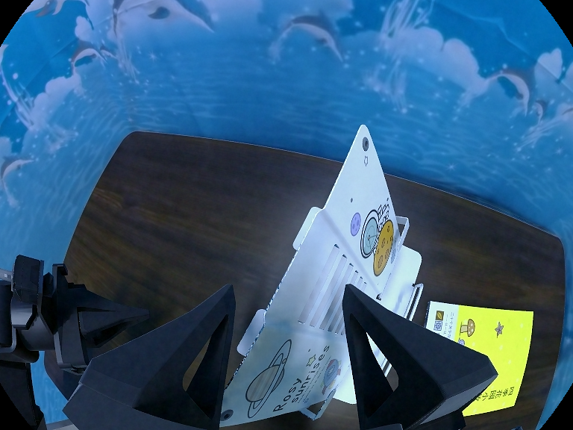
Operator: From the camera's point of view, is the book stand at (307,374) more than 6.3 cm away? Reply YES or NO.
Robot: YES
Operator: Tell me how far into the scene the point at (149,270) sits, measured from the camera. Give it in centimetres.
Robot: 28.2
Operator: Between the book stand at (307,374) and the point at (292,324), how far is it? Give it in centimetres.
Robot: 6.3
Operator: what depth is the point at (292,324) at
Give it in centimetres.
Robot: 11.6
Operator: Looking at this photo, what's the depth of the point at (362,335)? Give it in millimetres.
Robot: 88
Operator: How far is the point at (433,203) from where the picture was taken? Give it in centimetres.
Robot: 28.7
